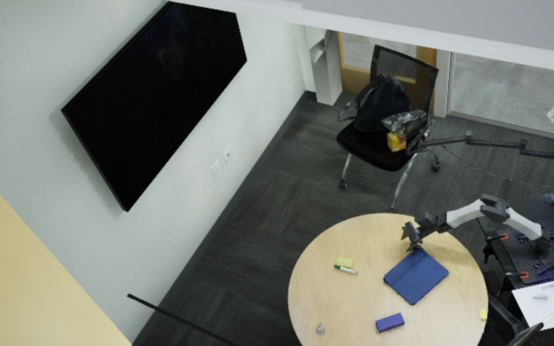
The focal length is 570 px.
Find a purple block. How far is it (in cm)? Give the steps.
Pixel: (397, 318)
Endpoints: (377, 327), (403, 318)
Apparent size = √((403 − 377)² + (327 − 318)²) = 28 px
Physical size ≈ 12.3 cm
Distance from the camera = focal length × physical size / apparent size = 570 × 12.3 / 28 = 250.4 cm
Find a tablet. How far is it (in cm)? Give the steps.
Pixel: (410, 278)
Endpoints: (402, 260), (429, 291)
Apparent size = √((429 − 402)² + (291 − 260)²) = 41 px
Physical size ≈ 19.5 cm
Distance from the camera = focal length × physical size / apparent size = 570 × 19.5 / 41 = 271.1 cm
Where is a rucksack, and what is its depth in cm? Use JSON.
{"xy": [388, 90], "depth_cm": 352.6}
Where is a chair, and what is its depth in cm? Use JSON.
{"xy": [409, 74], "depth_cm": 350.2}
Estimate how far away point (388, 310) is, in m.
2.656
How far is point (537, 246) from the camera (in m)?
2.639
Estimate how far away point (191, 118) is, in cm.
322.3
